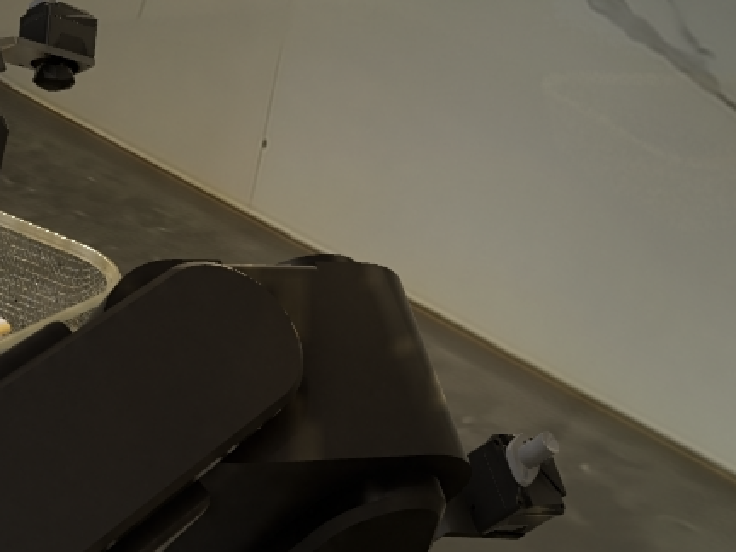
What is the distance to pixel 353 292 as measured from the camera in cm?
51.4

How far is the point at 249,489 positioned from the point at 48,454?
0.241 ft

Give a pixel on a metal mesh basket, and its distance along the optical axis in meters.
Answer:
(104, 264), 1.046 meters

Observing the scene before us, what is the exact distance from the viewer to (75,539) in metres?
0.411

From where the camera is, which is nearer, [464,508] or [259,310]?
[259,310]

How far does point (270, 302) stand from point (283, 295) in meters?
0.021

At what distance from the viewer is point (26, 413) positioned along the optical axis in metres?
0.422

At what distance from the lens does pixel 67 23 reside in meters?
0.815

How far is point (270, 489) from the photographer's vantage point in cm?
48.4

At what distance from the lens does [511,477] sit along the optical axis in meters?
0.616

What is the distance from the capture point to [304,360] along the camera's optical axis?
1.612 feet

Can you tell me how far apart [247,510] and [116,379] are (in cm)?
6.7

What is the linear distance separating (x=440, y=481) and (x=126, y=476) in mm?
116

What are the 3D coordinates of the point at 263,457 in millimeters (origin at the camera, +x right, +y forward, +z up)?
(-25, 467, -43)

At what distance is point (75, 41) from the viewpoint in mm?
816

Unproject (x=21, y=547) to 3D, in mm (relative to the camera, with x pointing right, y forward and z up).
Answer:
(-72, 403, -56)

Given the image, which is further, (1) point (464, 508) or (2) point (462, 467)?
(1) point (464, 508)

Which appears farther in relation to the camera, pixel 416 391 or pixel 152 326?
pixel 416 391
